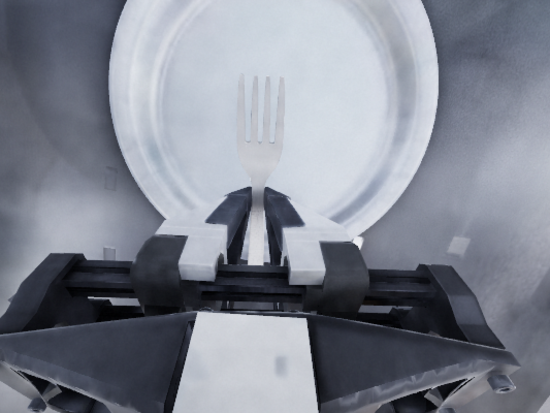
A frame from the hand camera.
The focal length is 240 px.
The camera sees the white fork @ (252, 153) at a depth of 14.3 cm.
Between the surface at (534, 220) and the surface at (212, 101), the object deeper in the scene is the surface at (534, 220).
Measured from the camera, the closer of the surface at (13, 354) and the surface at (541, 150) is the surface at (13, 354).
Of the two, the surface at (51, 212) and the surface at (350, 284), the farther is the surface at (51, 212).
The picture puts the surface at (183, 128) at a depth of 21.1 cm.
